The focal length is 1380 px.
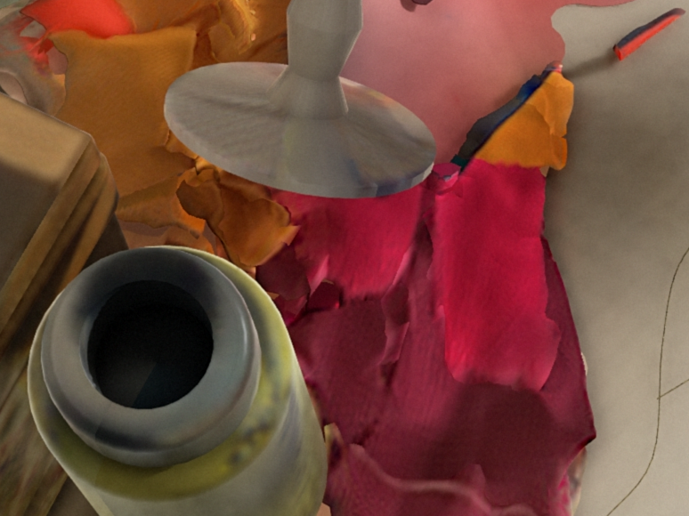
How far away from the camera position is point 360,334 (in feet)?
1.450

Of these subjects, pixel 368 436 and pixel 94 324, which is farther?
pixel 368 436

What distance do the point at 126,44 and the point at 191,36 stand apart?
0.90 inches

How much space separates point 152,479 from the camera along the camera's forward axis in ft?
0.899

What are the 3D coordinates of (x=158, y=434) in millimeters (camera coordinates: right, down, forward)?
(-35, 33, 257)

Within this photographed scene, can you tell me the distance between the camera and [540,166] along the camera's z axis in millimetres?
476

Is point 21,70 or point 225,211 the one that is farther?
point 21,70

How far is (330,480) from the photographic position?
426 mm

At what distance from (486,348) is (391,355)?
0.035 m

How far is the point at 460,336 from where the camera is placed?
0.450 meters

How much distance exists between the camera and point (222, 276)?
269 millimetres

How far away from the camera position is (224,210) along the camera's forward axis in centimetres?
44.8

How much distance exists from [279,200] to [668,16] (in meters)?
0.162

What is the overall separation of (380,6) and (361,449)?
152 mm

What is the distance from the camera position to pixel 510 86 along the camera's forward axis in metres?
0.487

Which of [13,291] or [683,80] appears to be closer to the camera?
[13,291]

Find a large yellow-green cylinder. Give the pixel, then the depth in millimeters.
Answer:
(215, 468), 276 millimeters

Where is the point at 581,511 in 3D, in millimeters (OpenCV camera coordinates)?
(77, 82, 444)

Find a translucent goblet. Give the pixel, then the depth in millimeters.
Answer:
(309,132), 317 millimeters
